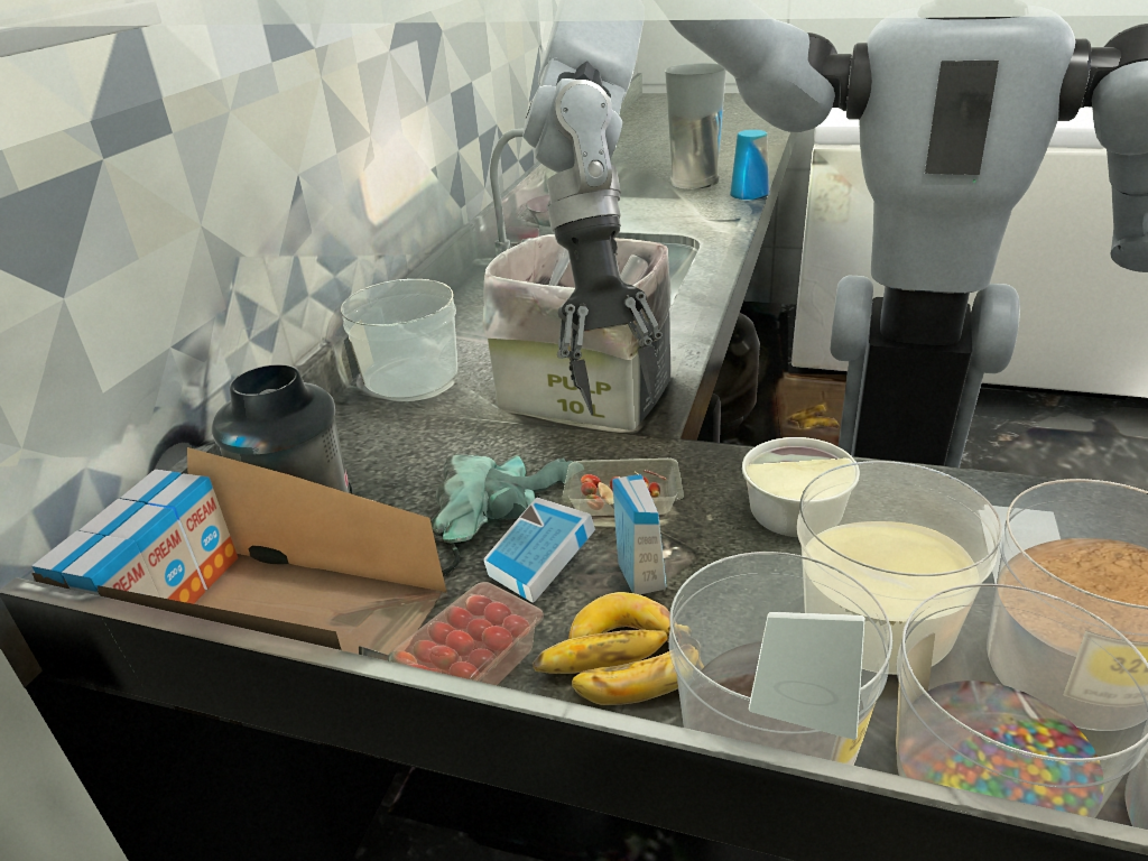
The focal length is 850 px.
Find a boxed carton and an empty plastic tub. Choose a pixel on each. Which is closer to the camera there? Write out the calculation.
Boxed carton: pixel (206, 518), depth ≈ 99.5 cm
Empty plastic tub: pixel (414, 313), depth ≈ 146.9 cm
Comparison: 99.5 < 146.9
Closer to the camera: boxed carton
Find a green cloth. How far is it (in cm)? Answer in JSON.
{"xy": [462, 510], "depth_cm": 106.6}
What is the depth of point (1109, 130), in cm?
115.0
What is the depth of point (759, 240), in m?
2.04
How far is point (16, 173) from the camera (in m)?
0.84
